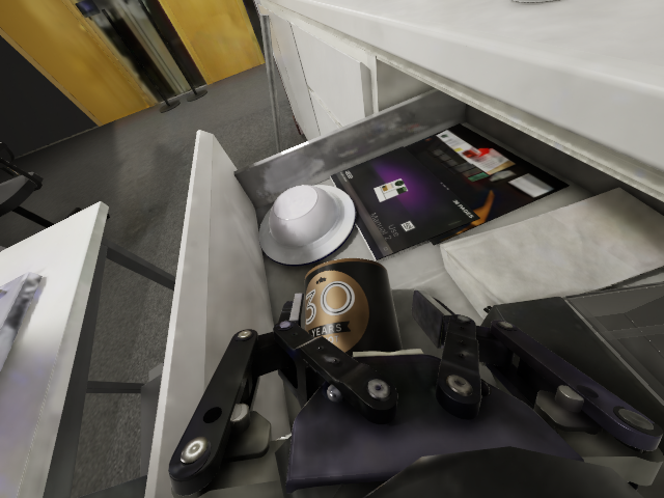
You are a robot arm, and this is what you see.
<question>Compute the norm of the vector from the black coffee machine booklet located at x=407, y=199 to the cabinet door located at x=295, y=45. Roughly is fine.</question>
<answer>81 centimetres</answer>
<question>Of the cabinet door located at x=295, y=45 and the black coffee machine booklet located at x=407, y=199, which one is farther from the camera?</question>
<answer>the cabinet door</answer>
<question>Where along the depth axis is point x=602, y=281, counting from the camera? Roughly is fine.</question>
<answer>21 centimetres</answer>
